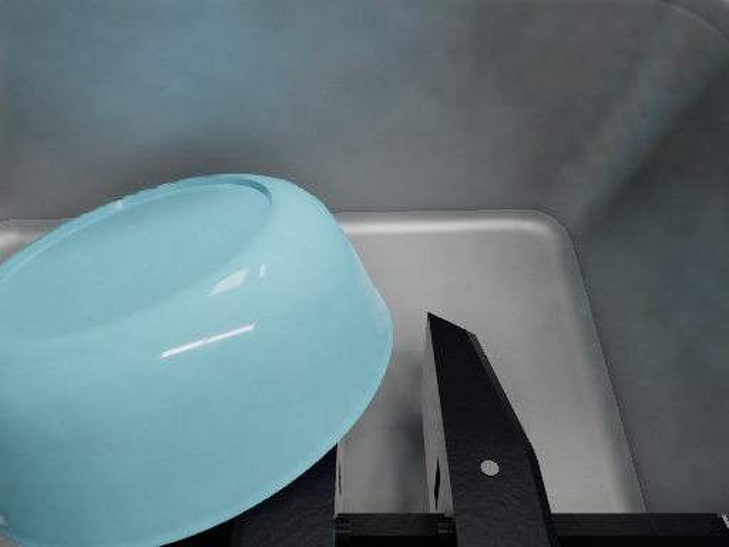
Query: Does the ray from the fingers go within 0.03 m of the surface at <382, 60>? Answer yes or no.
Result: No.
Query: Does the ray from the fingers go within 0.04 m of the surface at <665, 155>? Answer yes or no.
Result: No.
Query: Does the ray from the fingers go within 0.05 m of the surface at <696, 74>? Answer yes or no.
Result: No.
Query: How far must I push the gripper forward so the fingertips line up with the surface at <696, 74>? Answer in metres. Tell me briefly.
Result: About 0.026 m, forward only.
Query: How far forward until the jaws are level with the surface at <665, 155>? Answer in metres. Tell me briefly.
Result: Approximately 0.025 m.
